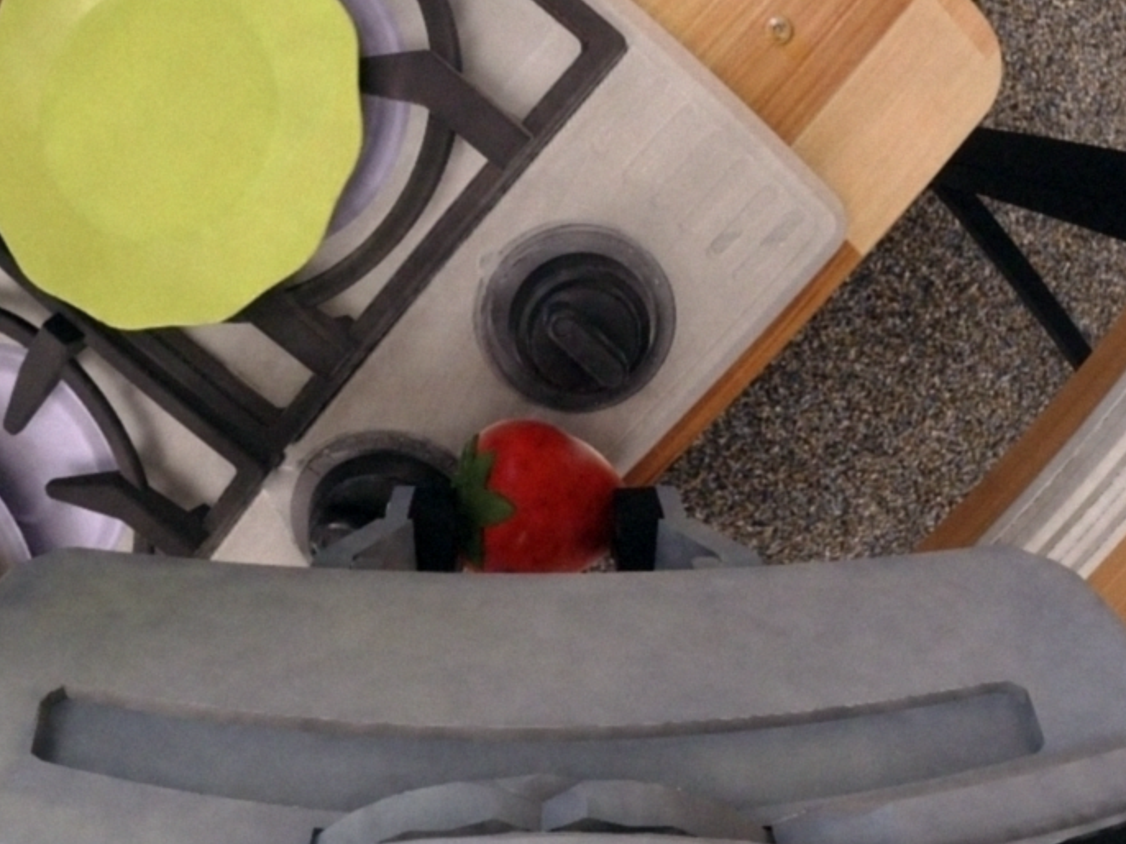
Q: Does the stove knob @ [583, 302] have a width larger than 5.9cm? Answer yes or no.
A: No
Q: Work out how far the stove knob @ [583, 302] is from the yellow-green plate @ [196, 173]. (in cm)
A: 9.3cm
